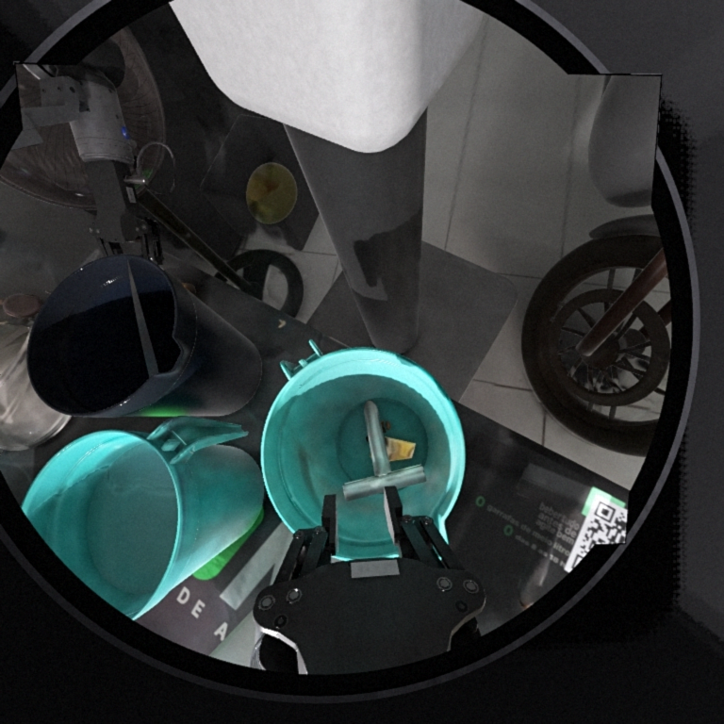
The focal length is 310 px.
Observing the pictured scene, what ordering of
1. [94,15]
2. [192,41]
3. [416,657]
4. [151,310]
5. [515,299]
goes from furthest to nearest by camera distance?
[515,299]
[151,310]
[192,41]
[416,657]
[94,15]

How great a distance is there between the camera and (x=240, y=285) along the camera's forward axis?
1128mm

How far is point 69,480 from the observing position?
0.29 m

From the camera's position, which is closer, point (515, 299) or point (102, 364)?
point (102, 364)

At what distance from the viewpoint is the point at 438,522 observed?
225 millimetres

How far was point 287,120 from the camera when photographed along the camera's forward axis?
0.23 m

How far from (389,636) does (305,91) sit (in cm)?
27.6

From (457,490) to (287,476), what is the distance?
0.456 feet

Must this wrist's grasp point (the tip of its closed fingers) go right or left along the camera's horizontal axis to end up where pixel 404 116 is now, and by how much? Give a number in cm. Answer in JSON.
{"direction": "right", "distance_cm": 2.8}

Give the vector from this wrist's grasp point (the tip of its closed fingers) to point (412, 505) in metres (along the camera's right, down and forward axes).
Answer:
(0.048, 0.048, 0.098)

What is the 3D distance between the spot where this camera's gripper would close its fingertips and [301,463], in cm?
12.1

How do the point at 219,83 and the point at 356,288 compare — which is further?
the point at 356,288

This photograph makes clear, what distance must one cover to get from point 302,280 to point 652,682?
1279mm

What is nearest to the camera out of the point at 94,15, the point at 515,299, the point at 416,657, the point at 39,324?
the point at 94,15

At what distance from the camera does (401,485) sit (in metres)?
0.32

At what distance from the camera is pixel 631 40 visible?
11 millimetres

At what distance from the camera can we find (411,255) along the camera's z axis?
43.2 cm

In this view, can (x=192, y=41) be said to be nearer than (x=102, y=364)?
Yes

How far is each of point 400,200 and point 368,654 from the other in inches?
13.39

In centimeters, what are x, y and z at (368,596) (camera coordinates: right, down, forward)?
(0.2, 9.1, 12.2)

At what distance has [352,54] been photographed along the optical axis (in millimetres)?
159

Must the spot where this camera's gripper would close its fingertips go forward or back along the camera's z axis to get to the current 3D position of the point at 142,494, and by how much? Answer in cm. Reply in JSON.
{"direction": "forward", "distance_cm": 11.7}

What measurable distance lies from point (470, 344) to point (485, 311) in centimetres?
9.9

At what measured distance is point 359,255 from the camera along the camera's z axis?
39.7 cm

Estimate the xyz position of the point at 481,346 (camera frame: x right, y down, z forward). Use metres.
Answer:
(0.308, -0.040, 0.811)

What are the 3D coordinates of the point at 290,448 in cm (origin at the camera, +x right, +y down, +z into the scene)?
(-6.5, 7.8, 28.6)

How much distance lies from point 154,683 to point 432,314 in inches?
34.47
